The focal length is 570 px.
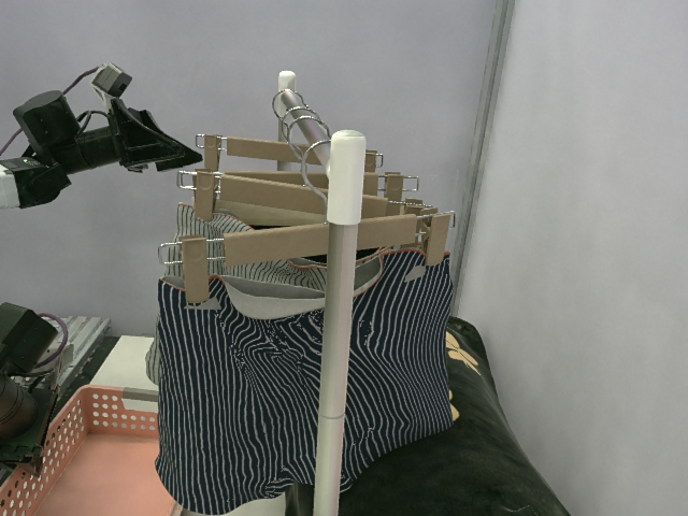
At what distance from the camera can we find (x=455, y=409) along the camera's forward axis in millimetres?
713

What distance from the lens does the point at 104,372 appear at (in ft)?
3.480

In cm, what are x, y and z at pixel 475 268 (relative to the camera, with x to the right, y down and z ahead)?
(25.7, 2.0, 110.5)

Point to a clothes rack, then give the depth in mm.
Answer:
(341, 209), 407 mm

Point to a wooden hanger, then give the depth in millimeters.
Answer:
[278,153], 849 millimeters

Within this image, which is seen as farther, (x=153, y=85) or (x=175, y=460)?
(x=153, y=85)

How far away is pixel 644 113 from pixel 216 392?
1.601 ft

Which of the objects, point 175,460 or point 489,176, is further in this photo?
point 489,176

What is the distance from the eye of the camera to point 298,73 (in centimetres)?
103.5

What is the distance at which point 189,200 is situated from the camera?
1135mm

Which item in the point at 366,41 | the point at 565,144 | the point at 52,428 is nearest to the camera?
the point at 565,144

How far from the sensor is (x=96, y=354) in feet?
3.741

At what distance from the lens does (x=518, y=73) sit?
0.929 meters

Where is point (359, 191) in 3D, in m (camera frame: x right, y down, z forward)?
(0.011, -0.048, 0.408)

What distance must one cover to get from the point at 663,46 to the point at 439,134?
565 millimetres

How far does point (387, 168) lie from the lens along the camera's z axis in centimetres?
110.3

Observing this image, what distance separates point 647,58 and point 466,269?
26.20 inches

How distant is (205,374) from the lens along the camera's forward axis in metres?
0.509

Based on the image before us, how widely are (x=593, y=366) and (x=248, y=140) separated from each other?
22.01 inches
